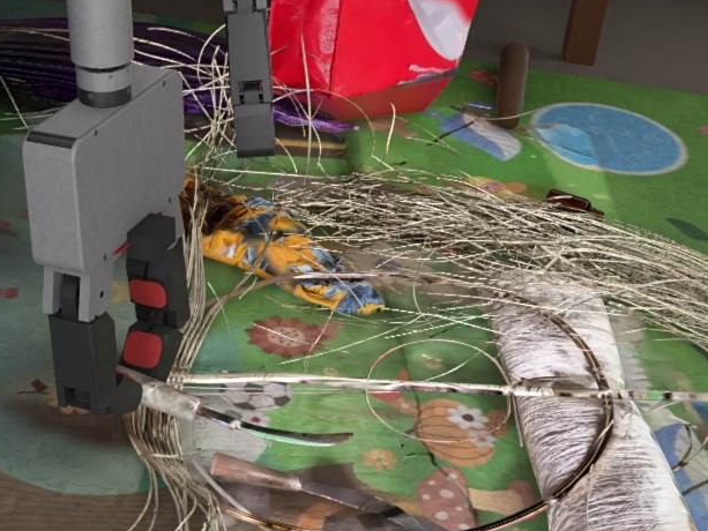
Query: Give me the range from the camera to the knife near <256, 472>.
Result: 1.4 meters
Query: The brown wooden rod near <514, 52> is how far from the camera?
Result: 2.6 meters
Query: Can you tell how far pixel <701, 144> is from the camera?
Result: 2.5 meters
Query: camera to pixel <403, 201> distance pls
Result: 2.0 meters
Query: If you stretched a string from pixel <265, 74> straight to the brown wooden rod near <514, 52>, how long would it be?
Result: 1.3 meters
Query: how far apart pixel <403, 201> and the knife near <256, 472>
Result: 0.6 meters
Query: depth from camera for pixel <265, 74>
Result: 1.4 meters
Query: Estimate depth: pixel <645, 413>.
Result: 1.7 meters
